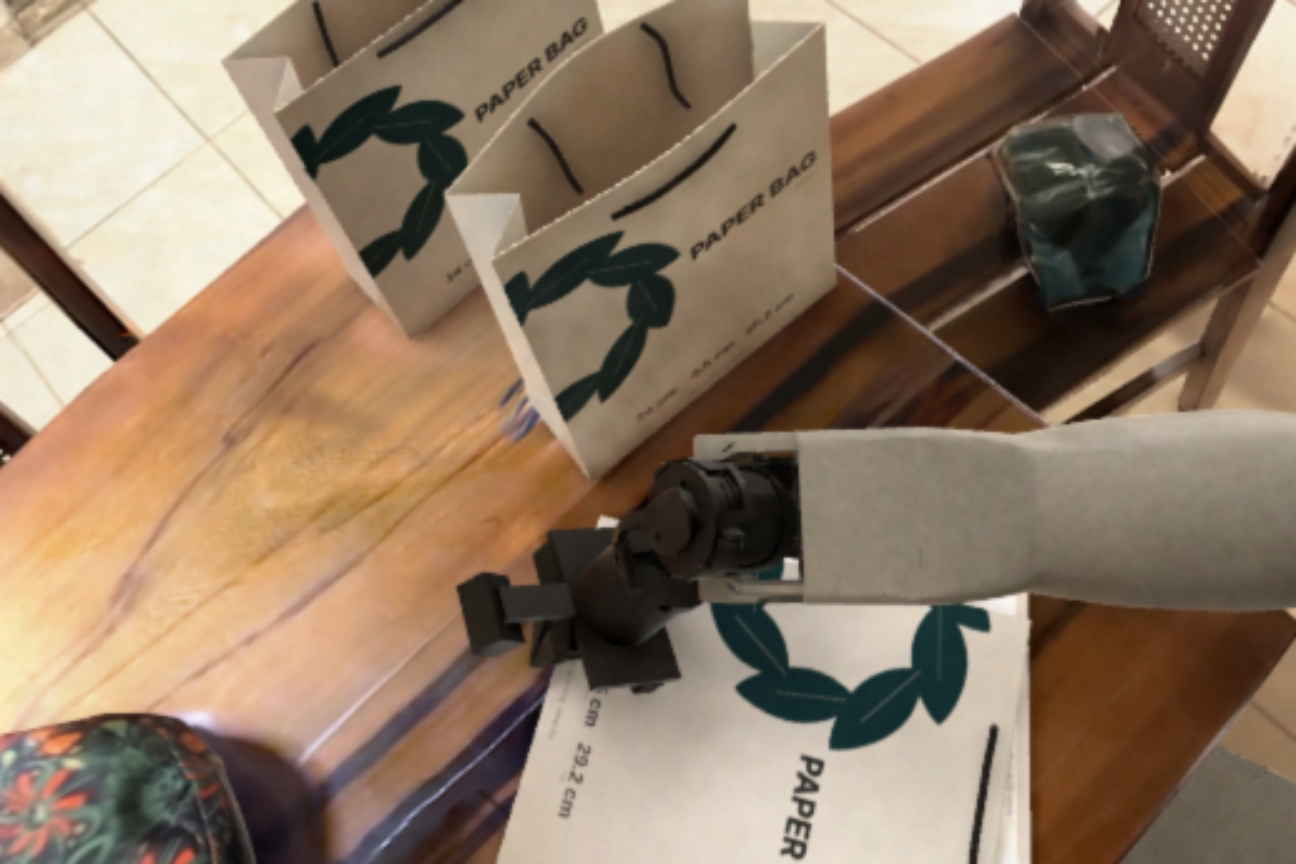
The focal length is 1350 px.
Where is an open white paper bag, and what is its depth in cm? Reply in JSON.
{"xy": [689, 247], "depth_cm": 84.6}
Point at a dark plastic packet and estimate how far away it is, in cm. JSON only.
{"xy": [1078, 164], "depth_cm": 132.4}
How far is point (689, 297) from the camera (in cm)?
89.0
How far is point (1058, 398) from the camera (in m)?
1.325
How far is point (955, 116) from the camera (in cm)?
150.9
